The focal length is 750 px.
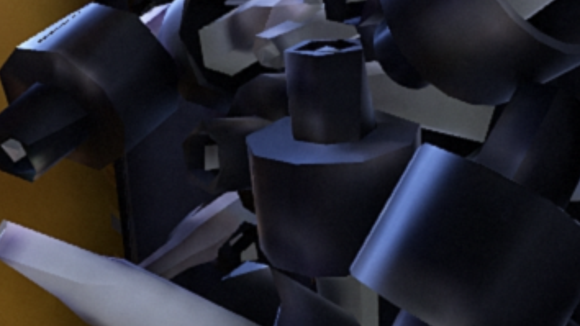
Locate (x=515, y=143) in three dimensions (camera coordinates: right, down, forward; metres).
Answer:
(0.030, -0.003, 0.096)

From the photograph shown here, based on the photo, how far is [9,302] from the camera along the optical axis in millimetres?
163

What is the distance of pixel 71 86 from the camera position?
15.7 cm

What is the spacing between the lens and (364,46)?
17.5 cm

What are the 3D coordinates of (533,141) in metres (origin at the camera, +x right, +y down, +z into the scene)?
(0.032, -0.003, 0.095)

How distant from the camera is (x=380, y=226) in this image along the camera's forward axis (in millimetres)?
97

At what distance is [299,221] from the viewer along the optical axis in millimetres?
121

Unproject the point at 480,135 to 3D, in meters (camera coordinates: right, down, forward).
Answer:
(0.041, -0.006, 0.156)

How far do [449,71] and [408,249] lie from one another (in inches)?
1.03

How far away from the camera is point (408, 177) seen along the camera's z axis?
0.316 ft

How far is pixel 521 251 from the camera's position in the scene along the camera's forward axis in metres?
0.086

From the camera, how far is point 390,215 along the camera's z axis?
96 millimetres

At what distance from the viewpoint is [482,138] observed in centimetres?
15.8
